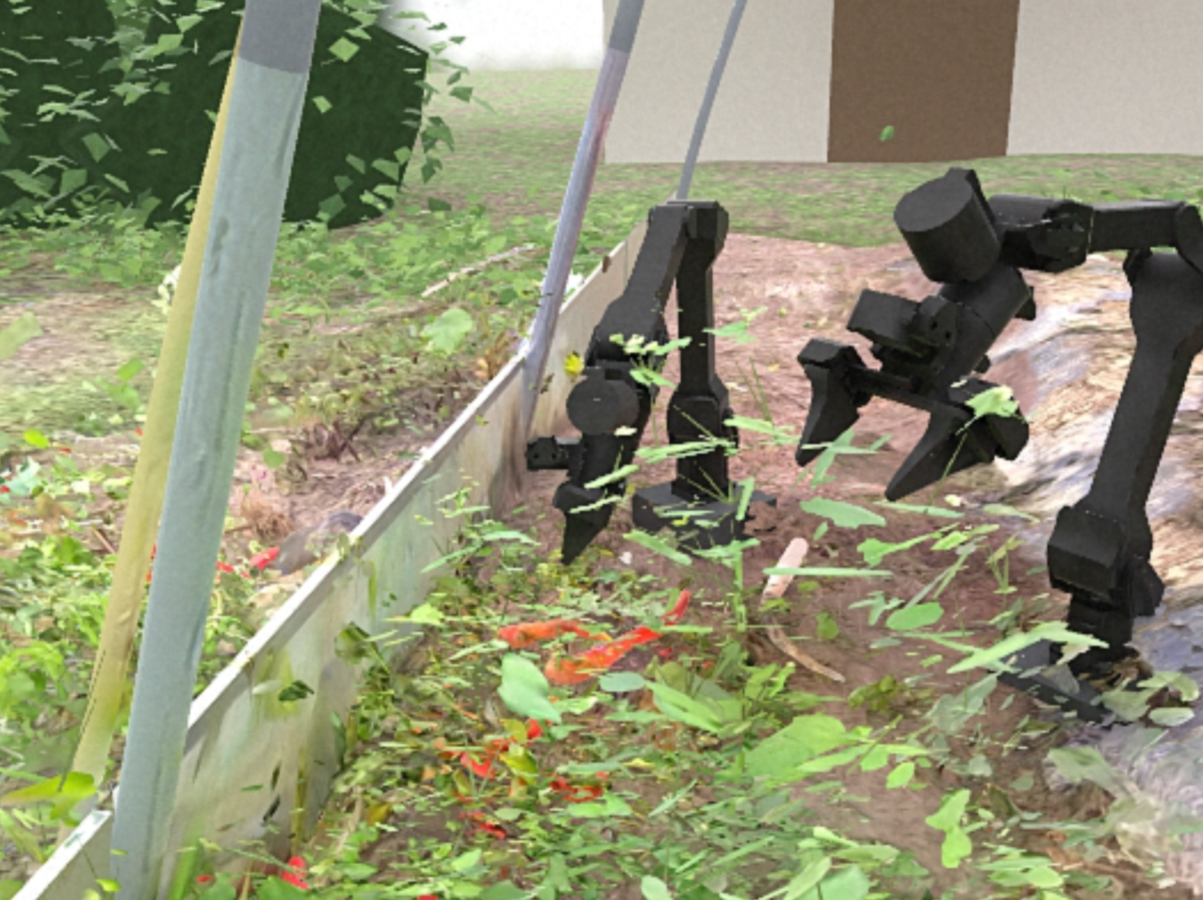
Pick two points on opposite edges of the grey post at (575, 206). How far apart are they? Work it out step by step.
True size ≈ 49.6 cm
Edge pixels: (522, 412), (617, 50)
Apparent size = √((617 - 522)² + (412 - 50)²) = 374 px
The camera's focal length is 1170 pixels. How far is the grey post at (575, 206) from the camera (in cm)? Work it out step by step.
Distance from the camera = focal length × true size / apparent size = 1170 × 49.6 / 374 = 155.2 cm
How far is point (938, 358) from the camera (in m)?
0.846
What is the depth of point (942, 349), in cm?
84.6
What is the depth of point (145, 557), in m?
0.658
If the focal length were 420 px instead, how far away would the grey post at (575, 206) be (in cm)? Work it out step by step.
Distance from the camera = focal length × true size / apparent size = 420 × 49.6 / 374 = 55.7 cm
